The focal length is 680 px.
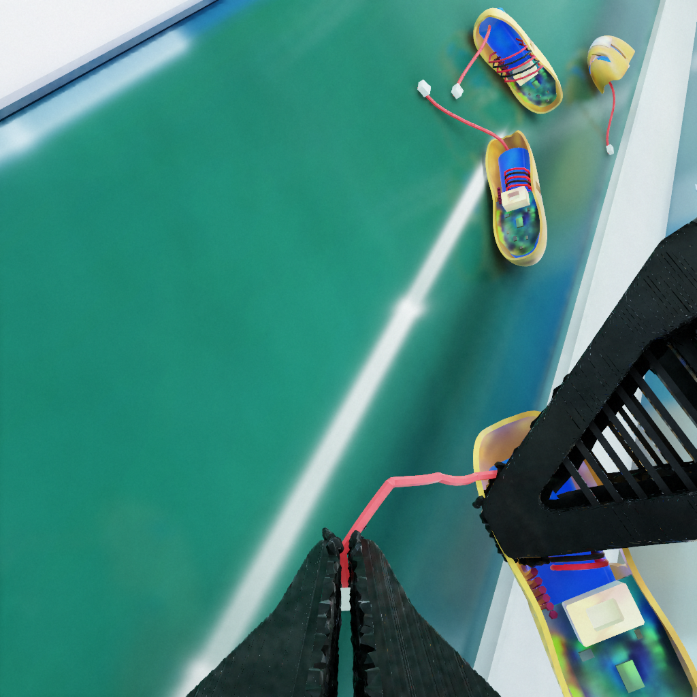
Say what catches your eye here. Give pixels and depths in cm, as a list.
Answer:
- yellow shell [522, 182]: 41.9 cm

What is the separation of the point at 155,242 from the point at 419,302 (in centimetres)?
14.9

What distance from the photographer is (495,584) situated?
0.327 meters

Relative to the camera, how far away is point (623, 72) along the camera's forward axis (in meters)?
0.627

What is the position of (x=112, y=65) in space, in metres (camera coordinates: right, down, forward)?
(-0.084, -0.101, 0.241)

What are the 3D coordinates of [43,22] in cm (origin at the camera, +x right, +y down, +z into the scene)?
(-9.5, -10.1, 21.1)

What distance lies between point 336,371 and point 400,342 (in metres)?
0.050

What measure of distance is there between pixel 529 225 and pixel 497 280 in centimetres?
3.7

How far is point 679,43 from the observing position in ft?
3.133

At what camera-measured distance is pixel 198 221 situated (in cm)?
25.1

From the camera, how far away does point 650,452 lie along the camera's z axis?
0.193 metres

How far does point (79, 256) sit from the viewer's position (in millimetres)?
213

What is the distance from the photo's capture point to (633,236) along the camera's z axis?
0.583m

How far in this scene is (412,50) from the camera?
0.406 m

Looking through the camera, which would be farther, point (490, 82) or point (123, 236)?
point (490, 82)

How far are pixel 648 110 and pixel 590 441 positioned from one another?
27.12 inches

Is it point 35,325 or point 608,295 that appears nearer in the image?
point 35,325

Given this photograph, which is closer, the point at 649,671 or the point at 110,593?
the point at 649,671
